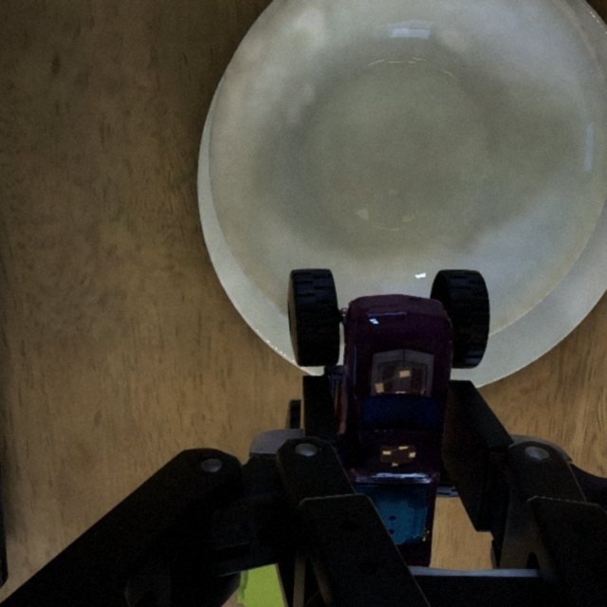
**Question:** Can you tell if the spot at pixel (43, 211) is closer to the camera than the spot at pixel (366, 510)? True or false?
**Answer:** False.

**Question:** How far off is the spot at pixel (474, 584) from the spot at pixel (0, 130)? Roughly is fine.
**Answer:** About 9in.

**Question:** I want to know how far the spot at pixel (466, 241) is from the spot at pixel (211, 371). Roughly is fine.
**Answer:** About 5in.

